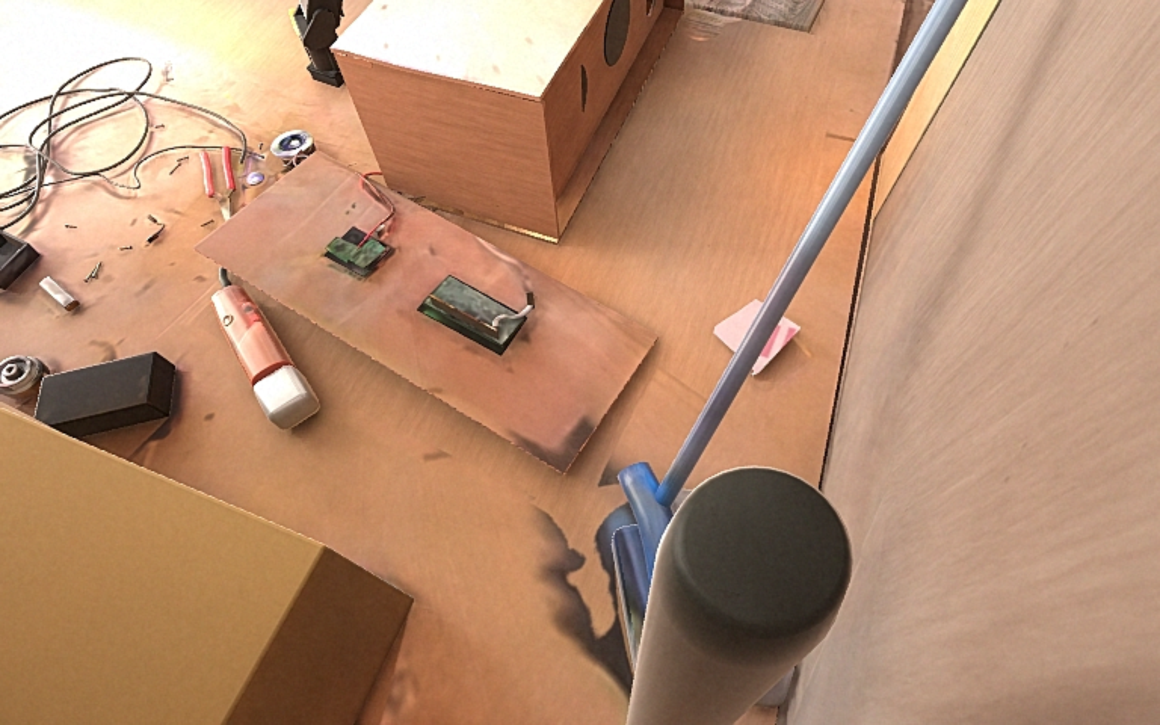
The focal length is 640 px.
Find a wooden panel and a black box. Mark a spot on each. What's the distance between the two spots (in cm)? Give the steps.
Wooden panel: at (503, 323), depth ~ 87.1 cm
Black box: at (106, 391), depth ~ 84.7 cm
Gap in the image plane ~ 52.9 cm
Depth gap = 87.1 - 84.7 = 2.4 cm
Distance = sqrt(gap in the image plane**2 + depth gap**2) = sqrt(52.9**2 + 2.4**2) = 53.0 cm
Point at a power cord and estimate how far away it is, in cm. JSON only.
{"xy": [40, 177], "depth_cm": 109.0}
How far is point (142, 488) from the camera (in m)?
0.53
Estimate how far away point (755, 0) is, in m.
1.29
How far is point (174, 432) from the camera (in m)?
0.87
